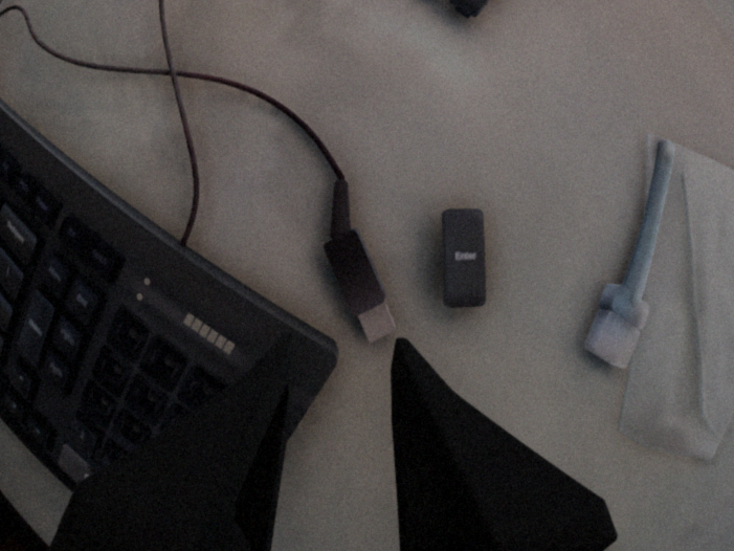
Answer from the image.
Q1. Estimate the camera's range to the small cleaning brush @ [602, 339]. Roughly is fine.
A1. 15 centimetres

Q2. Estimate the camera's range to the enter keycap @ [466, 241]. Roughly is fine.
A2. 14 centimetres

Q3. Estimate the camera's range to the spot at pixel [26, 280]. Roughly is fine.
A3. 13 centimetres

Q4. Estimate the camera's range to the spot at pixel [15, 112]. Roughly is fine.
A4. 14 centimetres

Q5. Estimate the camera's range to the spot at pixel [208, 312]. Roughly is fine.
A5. 13 centimetres

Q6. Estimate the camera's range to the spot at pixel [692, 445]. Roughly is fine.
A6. 16 centimetres

